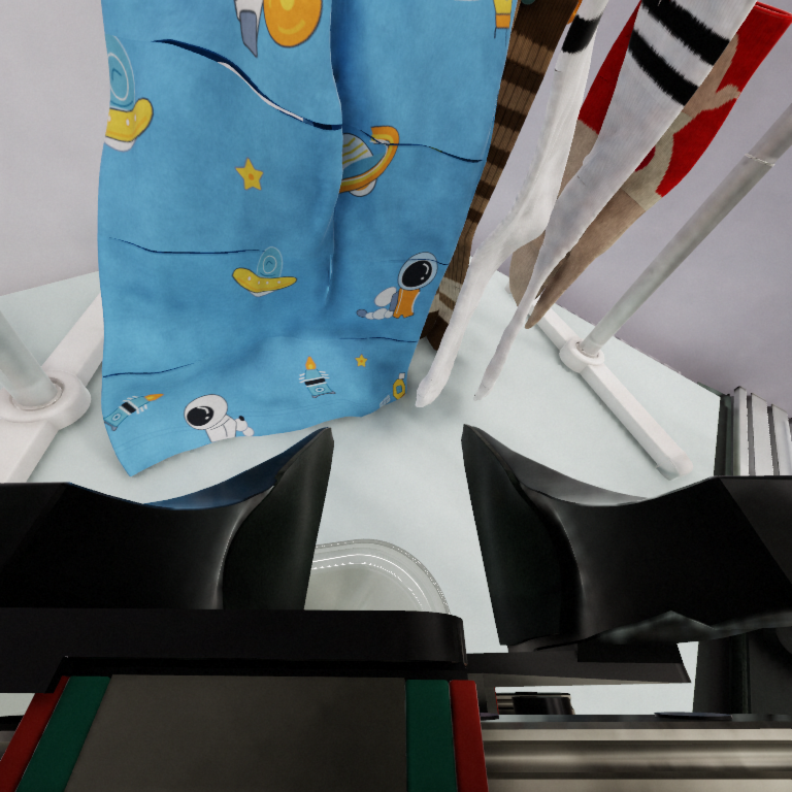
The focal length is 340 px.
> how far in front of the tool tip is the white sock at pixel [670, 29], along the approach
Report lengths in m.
0.155 metres along the approach axis.
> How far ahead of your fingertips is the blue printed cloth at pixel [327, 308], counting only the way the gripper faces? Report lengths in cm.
Still 16.5 centimetres.
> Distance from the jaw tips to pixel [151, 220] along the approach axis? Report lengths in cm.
I'd say 9.5 centimetres.
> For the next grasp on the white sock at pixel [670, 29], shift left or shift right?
Should be right.
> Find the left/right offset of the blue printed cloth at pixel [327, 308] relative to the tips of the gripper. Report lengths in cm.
Estimate: 6.0 centimetres to the left.
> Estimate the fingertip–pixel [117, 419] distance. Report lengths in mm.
Approximately 223 millimetres.
